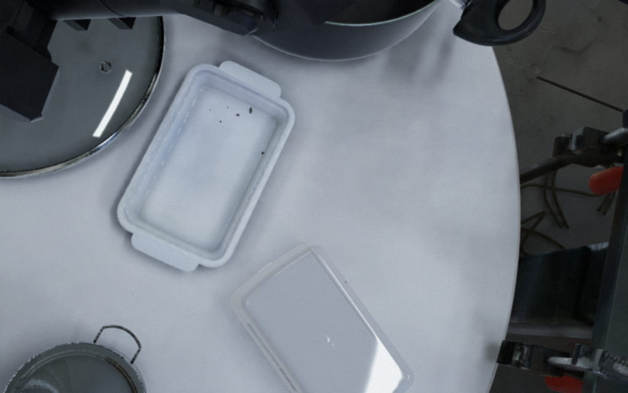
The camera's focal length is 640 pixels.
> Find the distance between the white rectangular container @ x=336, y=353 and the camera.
48.3 cm
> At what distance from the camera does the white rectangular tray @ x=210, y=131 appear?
55.7 cm
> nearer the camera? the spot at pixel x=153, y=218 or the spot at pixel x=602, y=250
the spot at pixel x=153, y=218
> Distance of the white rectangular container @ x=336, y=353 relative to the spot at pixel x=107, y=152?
25.6 cm
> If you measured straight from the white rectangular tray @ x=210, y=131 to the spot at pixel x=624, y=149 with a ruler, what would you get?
36.4 cm
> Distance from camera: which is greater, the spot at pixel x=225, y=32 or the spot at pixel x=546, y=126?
the spot at pixel x=546, y=126
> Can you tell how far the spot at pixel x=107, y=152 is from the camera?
54.2 cm
